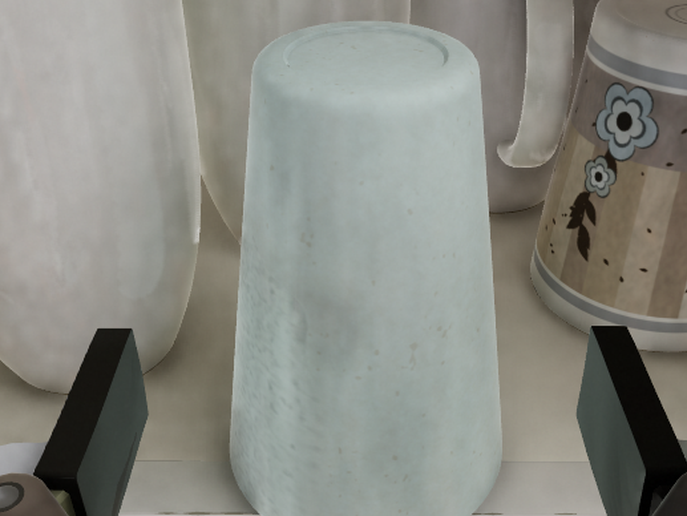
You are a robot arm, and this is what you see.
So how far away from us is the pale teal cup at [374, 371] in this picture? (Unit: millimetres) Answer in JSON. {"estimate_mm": 200}
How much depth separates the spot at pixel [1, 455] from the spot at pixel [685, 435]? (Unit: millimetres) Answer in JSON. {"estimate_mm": 135}
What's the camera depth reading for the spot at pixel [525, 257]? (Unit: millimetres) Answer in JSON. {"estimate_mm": 350}
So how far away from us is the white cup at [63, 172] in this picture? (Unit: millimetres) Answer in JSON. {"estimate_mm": 220}
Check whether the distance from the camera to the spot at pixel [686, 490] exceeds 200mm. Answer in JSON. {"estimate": false}
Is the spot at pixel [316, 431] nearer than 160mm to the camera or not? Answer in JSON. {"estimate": false}
